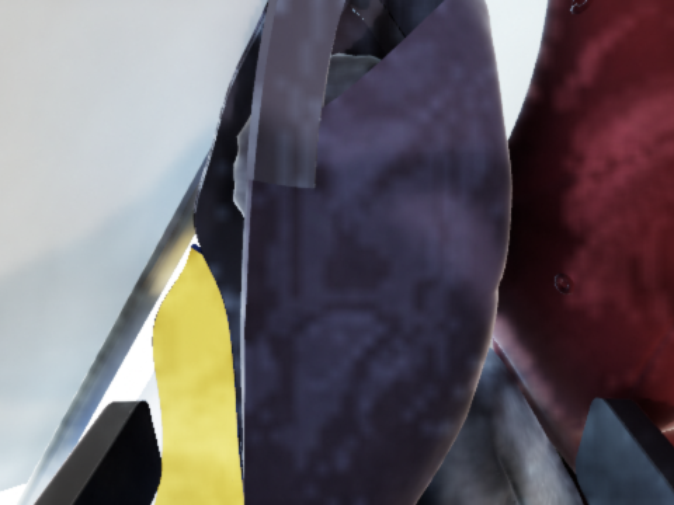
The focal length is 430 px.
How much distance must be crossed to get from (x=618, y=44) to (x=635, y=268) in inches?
1.56

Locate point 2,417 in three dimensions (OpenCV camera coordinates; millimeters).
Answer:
(-181, 89, 239)

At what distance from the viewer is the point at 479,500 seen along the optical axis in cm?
12.8

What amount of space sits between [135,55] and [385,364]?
6.35 inches

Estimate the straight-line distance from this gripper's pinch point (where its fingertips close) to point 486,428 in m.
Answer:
0.06

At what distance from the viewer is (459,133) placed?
70 millimetres

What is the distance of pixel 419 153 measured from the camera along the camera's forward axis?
70 millimetres

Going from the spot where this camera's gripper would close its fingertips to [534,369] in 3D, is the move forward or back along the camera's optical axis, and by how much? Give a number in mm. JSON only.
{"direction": "forward", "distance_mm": 24}

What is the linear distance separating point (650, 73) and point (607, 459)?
68 mm

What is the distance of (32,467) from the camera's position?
28.2cm

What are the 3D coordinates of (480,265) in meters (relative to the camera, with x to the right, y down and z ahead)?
(0.026, 0.002, 0.076)

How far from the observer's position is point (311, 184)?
7.3cm

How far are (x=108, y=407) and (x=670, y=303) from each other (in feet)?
0.34

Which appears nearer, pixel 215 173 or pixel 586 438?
pixel 586 438

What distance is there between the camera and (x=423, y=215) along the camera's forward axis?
7.3 cm

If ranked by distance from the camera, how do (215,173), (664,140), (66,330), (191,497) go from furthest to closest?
(66,330), (191,497), (215,173), (664,140)

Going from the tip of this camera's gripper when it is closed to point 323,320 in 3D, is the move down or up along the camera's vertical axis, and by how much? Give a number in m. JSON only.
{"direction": "up", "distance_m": 0.020}

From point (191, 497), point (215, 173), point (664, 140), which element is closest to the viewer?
point (664, 140)

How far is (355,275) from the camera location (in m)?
0.08

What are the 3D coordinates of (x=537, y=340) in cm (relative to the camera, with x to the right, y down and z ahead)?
(5.2, 2.3, 11.0)

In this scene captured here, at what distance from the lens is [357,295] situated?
78 mm

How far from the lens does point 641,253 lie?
74 mm

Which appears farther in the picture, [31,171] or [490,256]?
[31,171]

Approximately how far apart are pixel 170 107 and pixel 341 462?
172mm

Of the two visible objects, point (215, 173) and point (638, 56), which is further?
point (215, 173)

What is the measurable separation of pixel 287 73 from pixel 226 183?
0.10 meters

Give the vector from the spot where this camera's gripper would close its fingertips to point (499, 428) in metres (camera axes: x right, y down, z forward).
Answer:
(0.046, 0.025, 0.039)
